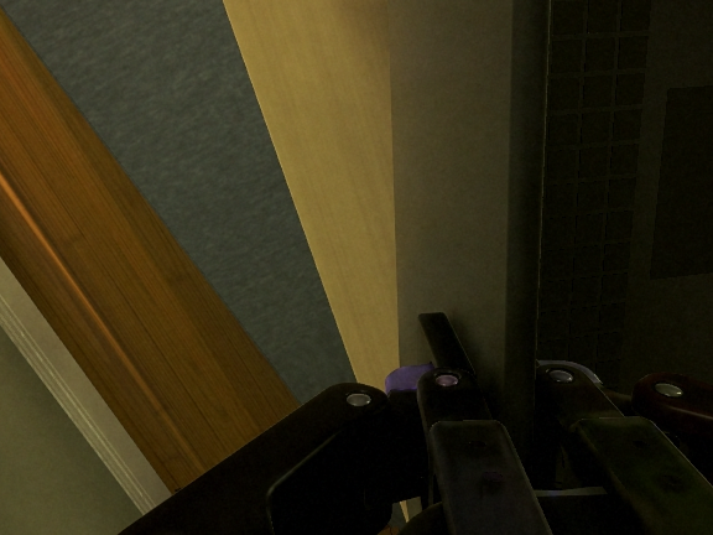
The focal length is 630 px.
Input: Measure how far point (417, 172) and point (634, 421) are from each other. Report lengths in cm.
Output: Approx. 13.5 cm
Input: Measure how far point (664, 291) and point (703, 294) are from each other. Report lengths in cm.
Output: Approx. 2.8 cm
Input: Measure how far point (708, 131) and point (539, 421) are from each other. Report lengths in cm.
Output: Approx. 30.3 cm
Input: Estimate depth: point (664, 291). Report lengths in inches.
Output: Approx. 15.1 in
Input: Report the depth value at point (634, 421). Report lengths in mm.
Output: Approx. 101 mm
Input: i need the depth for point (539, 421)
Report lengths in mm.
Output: Approx. 125 mm
